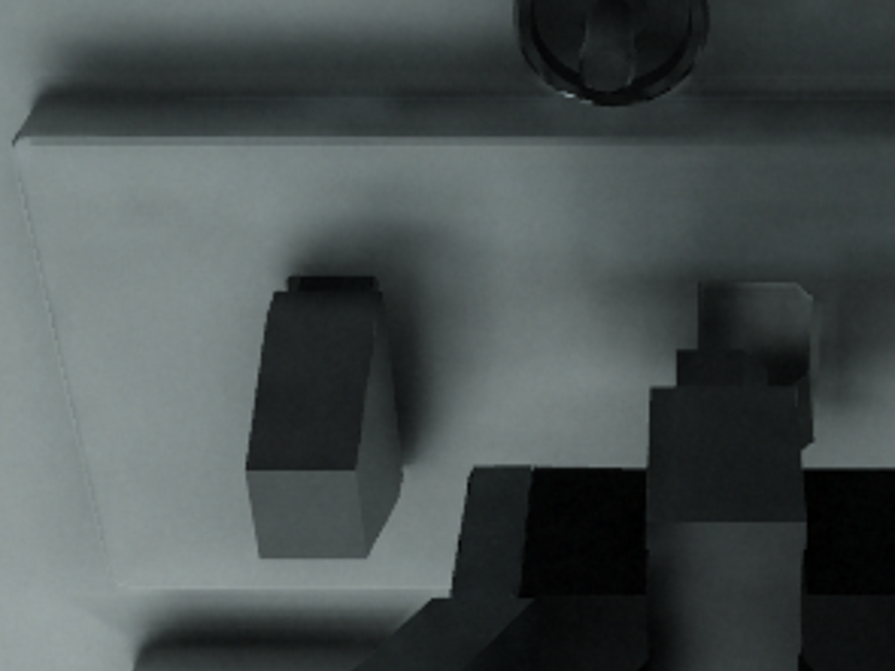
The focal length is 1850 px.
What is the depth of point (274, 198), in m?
0.156
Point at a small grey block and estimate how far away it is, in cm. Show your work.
Location: (735, 456)
Edge pixels: (646, 535), (807, 535)
Apparent size = 807 - 646 = 161 px
Real size: about 1.2 cm
Depth = focal length * real size / apparent size = 1850 * 1.2 / 161 = 13.8 cm
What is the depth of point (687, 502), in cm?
14.0
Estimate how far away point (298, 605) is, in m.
0.192
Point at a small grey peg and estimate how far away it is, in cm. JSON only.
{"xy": [320, 463], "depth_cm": 14.9}
